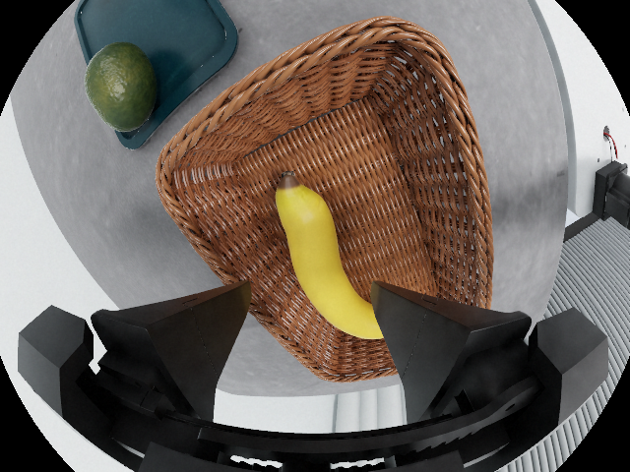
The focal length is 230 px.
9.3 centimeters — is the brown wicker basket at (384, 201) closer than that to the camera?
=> No.
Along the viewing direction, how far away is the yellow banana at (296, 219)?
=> 15.2 centimeters.
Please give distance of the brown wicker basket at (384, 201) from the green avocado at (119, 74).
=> 23.1 centimeters.
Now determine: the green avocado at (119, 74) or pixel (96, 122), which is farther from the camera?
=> Pixel (96, 122).
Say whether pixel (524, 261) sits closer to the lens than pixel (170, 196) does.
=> No.
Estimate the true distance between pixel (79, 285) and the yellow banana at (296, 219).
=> 54.2 centimeters.
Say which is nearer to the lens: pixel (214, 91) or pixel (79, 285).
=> Pixel (214, 91).
